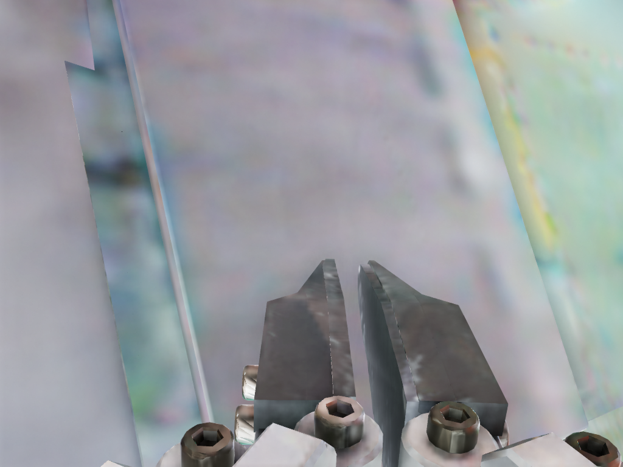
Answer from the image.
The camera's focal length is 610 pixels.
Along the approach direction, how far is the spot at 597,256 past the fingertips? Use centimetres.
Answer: Around 6.3 centimetres forward.
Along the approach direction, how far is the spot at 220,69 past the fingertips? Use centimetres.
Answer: Around 3.5 centimetres forward.
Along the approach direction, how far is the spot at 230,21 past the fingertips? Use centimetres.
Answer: Around 4.4 centimetres forward.
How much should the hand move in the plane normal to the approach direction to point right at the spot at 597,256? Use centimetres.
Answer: In the gripper's own frame, pointing the fingers straight at the spot at 597,256 calls for a shift of 8.9 centimetres to the right and 2.3 centimetres down.
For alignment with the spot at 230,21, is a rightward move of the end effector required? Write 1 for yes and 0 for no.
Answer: 0
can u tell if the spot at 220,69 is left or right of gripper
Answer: I'd say left.
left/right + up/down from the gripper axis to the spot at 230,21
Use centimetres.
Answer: You'd move 2.8 centimetres to the left and 5.1 centimetres up.
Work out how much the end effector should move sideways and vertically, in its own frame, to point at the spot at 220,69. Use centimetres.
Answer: The sideways and vertical offset from the gripper's axis to the spot at 220,69 is 3.0 centimetres to the left and 4.0 centimetres up.
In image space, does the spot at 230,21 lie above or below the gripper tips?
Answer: The spot at 230,21 appears above the gripper tips in the frame.
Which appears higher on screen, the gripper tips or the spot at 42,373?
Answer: The gripper tips are higher in the shot.
